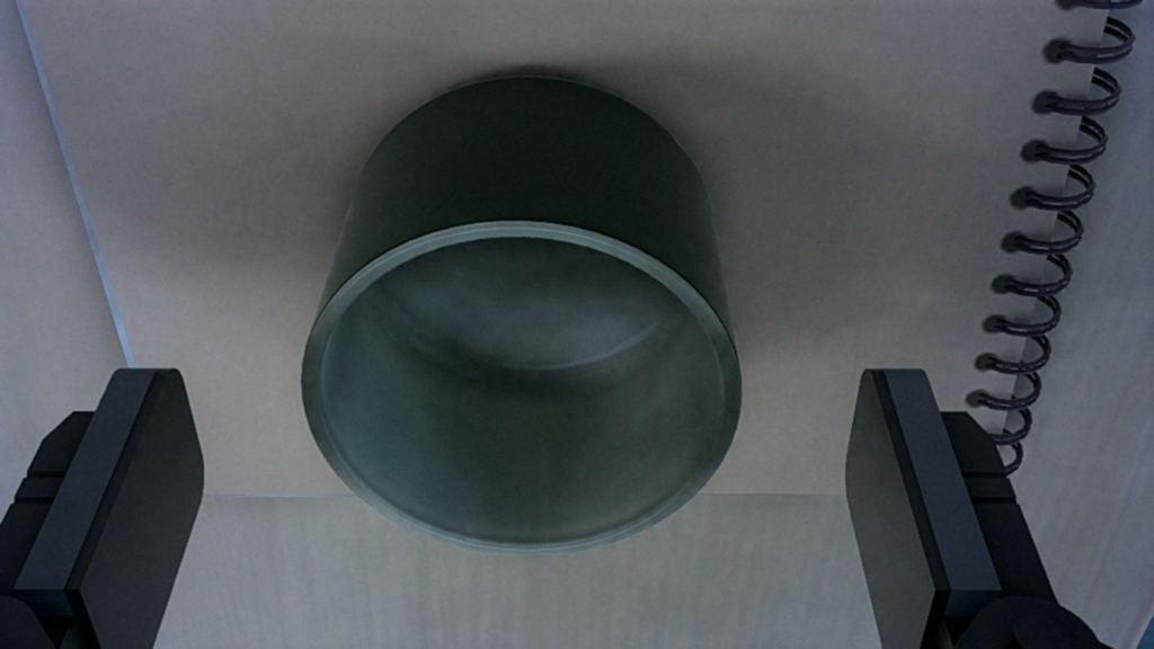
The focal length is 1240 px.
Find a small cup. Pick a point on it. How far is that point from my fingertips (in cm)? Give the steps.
Where the fingertips would meet: pixel (524, 391), depth ≈ 16.3 cm
Small cup: pixel (480, 296), depth ≈ 19.1 cm
Ahead = object depth - fingertip depth = 19.1 - 16.3 = 2.8 cm
Right of the fingertips ≈ -0.8 cm
Down from the fingertips ≈ -1.3 cm
Distance = sqrt(ahead^2 + right^2 + down^2) = sqrt(2.8^2 + (-0.8)^2 + (-1.3)^2) = 3.2 cm
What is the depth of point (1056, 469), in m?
0.237
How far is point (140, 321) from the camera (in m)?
0.202
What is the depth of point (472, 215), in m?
0.143
